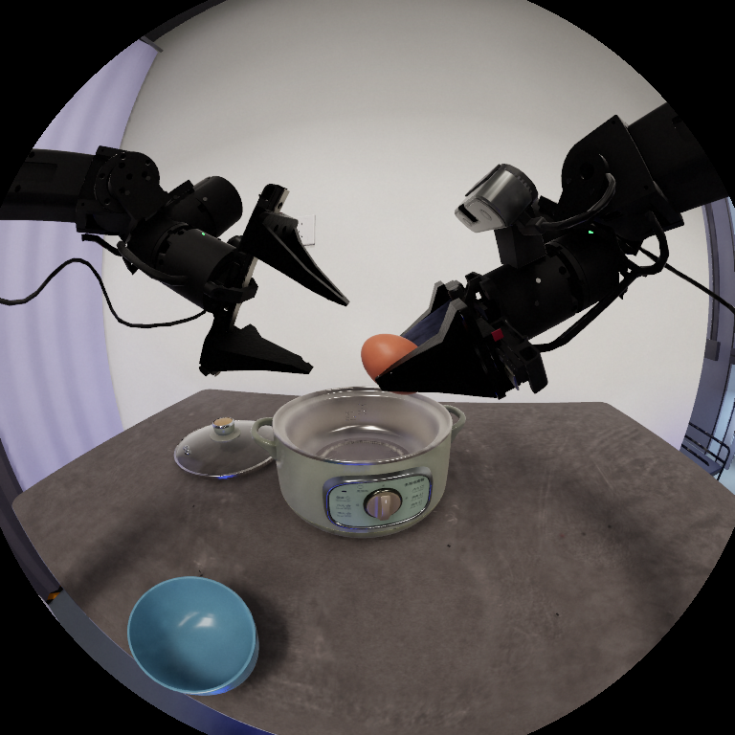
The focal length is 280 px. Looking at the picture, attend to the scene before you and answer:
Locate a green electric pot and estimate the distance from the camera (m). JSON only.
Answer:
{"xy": [355, 475], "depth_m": 0.254}

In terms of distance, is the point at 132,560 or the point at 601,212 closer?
the point at 601,212

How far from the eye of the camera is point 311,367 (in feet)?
0.731

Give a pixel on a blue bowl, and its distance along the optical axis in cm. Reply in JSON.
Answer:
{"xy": [198, 624], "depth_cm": 14.4}

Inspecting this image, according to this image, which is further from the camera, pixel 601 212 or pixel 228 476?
pixel 228 476

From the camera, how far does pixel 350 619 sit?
0.609ft

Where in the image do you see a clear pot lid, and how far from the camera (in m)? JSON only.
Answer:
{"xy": [223, 449], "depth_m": 0.440}

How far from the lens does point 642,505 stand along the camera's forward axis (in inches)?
9.66

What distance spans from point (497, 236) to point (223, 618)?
401 mm

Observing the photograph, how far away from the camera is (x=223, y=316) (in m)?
0.204

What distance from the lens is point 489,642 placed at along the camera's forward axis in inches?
5.63

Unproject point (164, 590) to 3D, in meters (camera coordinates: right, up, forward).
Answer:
(-0.185, -0.204, 0.142)

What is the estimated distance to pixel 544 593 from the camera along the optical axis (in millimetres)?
180

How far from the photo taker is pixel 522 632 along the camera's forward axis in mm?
144

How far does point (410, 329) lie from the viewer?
221 millimetres

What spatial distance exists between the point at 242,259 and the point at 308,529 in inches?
12.62

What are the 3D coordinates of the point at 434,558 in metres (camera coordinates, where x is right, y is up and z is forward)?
(0.079, -0.222, 0.261)

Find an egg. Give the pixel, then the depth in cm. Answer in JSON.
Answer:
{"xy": [383, 350], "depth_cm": 19.1}

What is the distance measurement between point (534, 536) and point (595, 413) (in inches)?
22.49

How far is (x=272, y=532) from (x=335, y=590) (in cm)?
12.1

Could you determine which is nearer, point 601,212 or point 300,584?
point 601,212
